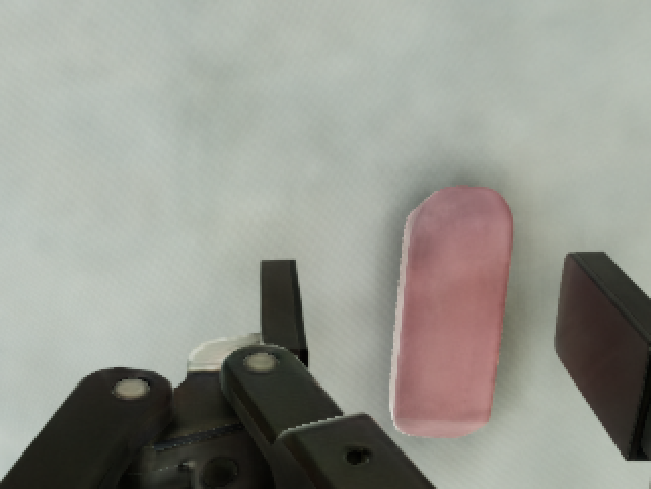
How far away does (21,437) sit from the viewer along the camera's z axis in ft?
0.71

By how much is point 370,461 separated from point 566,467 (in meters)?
0.13

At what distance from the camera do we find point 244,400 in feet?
0.37

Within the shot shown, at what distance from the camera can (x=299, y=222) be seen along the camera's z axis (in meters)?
0.19

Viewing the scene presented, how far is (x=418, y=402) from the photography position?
0.622ft

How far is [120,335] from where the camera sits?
0.642 ft

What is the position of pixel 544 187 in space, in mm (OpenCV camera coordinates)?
(45, -12, 191)

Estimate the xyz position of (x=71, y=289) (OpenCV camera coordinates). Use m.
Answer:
(-0.057, 0.010, 0.190)

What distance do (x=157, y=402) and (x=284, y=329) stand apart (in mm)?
30

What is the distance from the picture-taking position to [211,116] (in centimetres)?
17.4

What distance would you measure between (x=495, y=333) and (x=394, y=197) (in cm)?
3.5

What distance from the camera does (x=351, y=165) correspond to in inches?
7.34

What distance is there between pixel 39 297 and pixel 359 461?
0.12 metres

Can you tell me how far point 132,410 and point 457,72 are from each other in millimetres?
102

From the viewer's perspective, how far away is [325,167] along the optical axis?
186 mm

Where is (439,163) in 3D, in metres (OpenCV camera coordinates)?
(0.023, -0.017, 0.186)

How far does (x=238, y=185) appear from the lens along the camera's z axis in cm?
18.2
